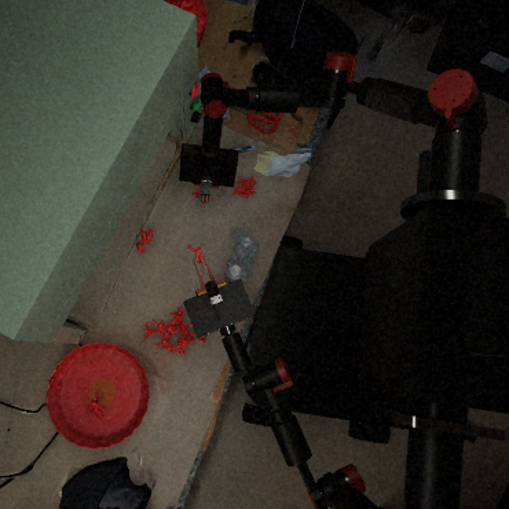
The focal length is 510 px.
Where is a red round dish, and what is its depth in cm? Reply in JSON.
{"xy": [95, 372], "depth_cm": 128.5}
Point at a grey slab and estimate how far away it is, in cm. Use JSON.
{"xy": [238, 252], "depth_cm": 132.9}
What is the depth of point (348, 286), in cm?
174.9
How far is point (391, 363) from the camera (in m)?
0.837
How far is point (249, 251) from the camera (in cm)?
133.0
